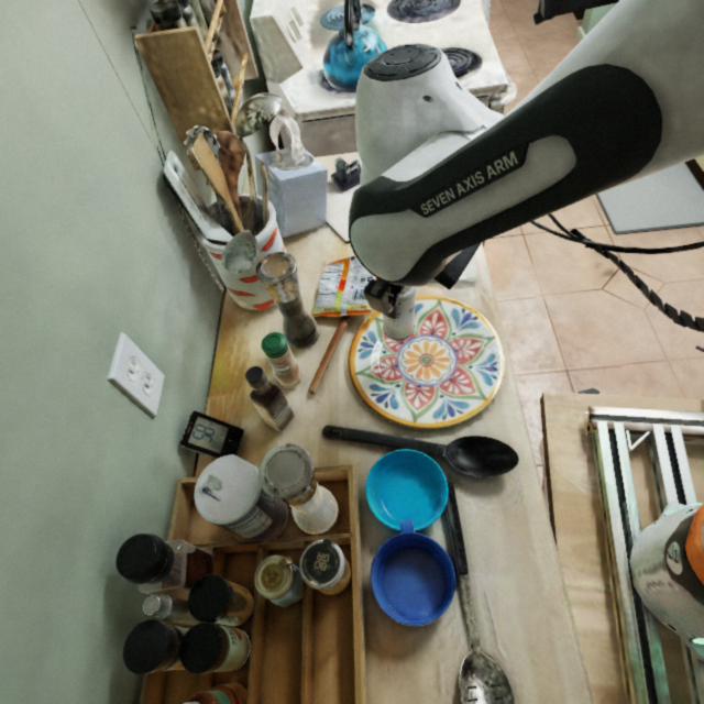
how far away is the patterned round plate near 453,392 from the dark blue bowl near 399,582
(Unit: millimeters) Just the number.
Answer:
300
Range to the steel spoon near 488,670 in millimeters? Just the number.
Answer:
572
How much is the distance from the steel spoon near 488,670 to point 585,250 in millimeters? Just the number.
Answer:
1945
I'd like to know the distance between the light blue bowl near 398,473 and the black spoon near 460,452. (Unit: millimeters) Just the number.
Answer:
100
Is the patterned round plate near 453,392 less than 400 millimetres from the camera?
Answer:
No.
Tell me how much more distant the light blue bowl near 398,473 is than point 294,593. (Unit: millimeters) Just the number.
Answer:
128
Report the depth difference of point 671,300 with respect to point 201,609. (Unit: millimeters) Just the number.
Answer:
1351
How far back from the lens is the dark blue bowl near 399,582 in millimeters? Just the number.
Answer:
638
